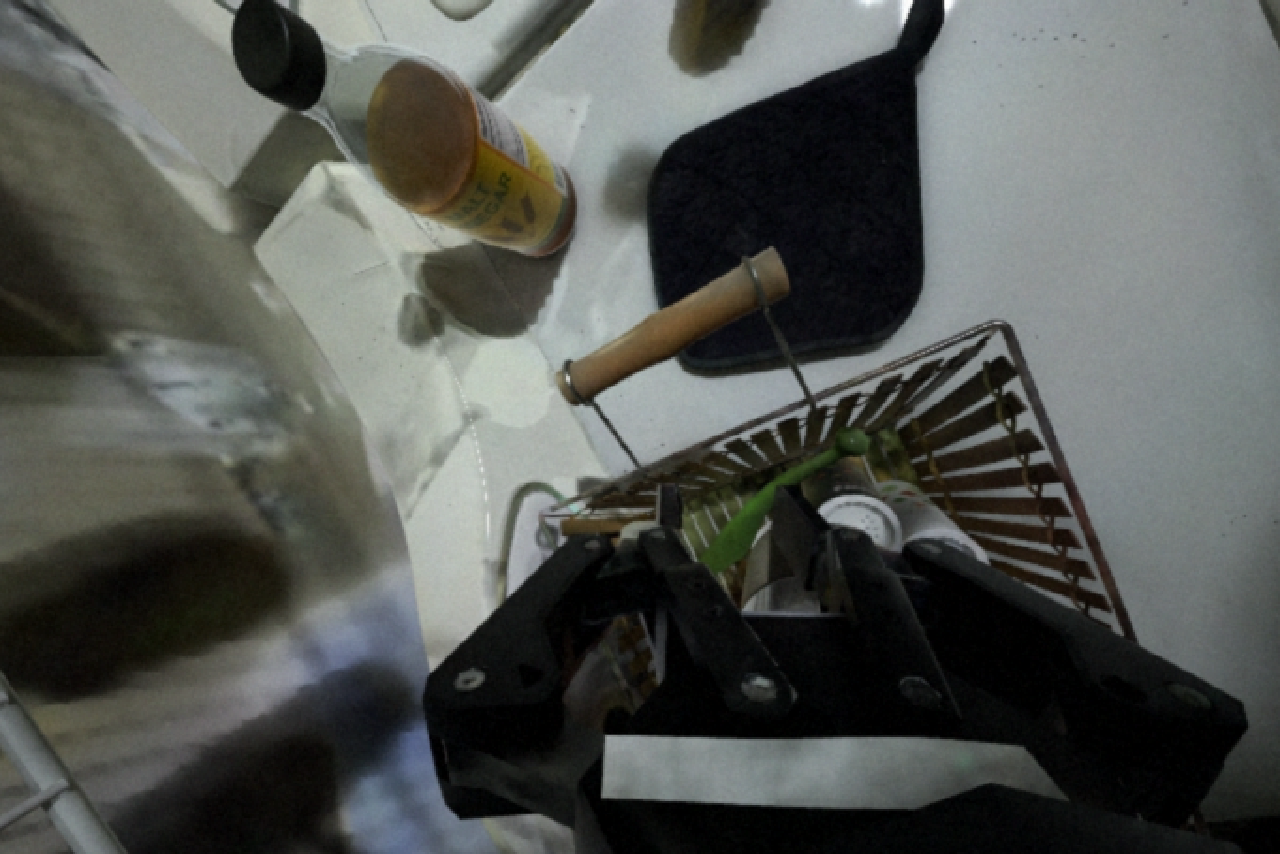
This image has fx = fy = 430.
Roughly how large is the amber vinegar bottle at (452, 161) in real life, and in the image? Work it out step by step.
Physical span ≈ 16.2 cm
Edge pixels: (325, 58), (559, 247)
Span in pixels = sqrt((559 - 325)^2 + (247 - 58)^2) = 301 px
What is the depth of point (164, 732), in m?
0.329
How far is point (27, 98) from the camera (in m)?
0.460
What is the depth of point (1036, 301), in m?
0.253
